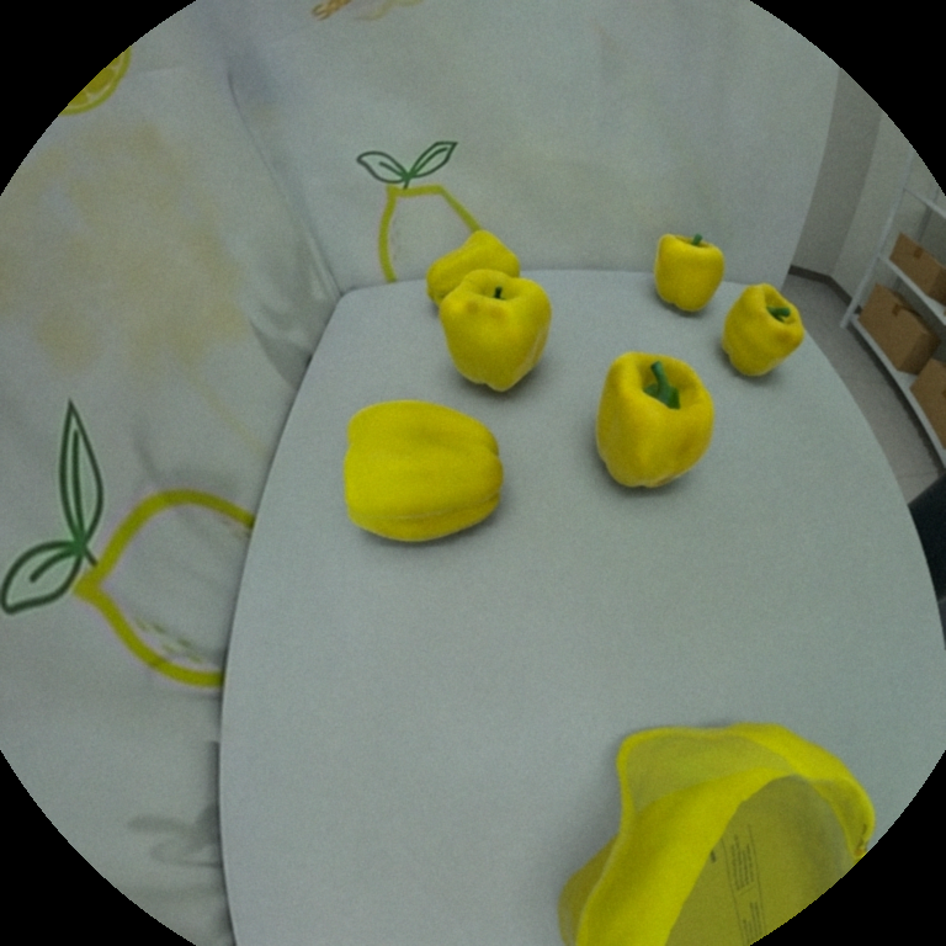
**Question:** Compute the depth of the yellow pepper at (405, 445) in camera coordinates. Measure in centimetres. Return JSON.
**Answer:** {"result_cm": 18.2}

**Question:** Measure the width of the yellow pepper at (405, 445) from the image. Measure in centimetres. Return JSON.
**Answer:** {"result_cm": 8.4}

